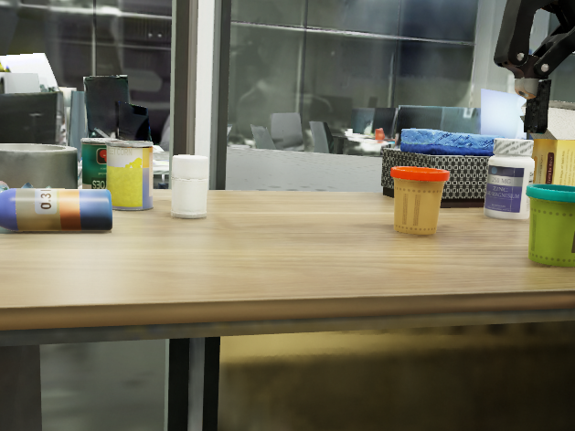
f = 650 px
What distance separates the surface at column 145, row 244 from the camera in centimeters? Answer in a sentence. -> The surface at column 145, row 244 has a depth from the camera of 48.3cm.
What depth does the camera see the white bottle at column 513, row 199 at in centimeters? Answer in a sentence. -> The white bottle at column 513, row 199 sits 66.2cm from the camera.
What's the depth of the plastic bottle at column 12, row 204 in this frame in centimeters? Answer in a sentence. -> Along the camera's viewing axis, the plastic bottle at column 12, row 204 is 49.0cm out.
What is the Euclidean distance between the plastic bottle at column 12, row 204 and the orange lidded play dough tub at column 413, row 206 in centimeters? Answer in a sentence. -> Between the plastic bottle at column 12, row 204 and the orange lidded play dough tub at column 413, row 206, the distance is 32.5cm.
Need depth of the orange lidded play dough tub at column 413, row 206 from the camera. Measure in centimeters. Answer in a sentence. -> From the viewpoint of this photo, the orange lidded play dough tub at column 413, row 206 is 56.0cm away.
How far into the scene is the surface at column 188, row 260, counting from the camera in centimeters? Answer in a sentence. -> The distance between the lens and the surface at column 188, row 260 is 43.9cm.
